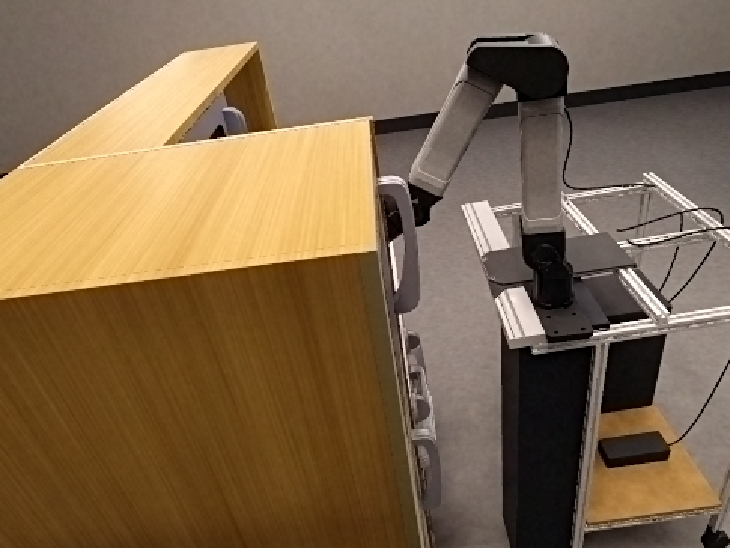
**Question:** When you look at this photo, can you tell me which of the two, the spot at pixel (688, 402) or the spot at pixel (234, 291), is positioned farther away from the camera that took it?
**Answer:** The spot at pixel (688, 402)

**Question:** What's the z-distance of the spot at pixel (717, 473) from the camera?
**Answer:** Roughly 52.4 inches

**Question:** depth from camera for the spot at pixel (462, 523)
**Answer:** Roughly 51.9 inches

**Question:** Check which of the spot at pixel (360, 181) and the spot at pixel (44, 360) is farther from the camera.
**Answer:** The spot at pixel (360, 181)

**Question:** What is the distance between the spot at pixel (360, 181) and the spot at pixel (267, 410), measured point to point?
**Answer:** Roughly 7.4 inches

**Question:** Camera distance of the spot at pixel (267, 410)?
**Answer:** Roughly 15.9 inches

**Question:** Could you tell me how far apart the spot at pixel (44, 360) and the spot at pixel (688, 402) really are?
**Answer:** Roughly 65.1 inches

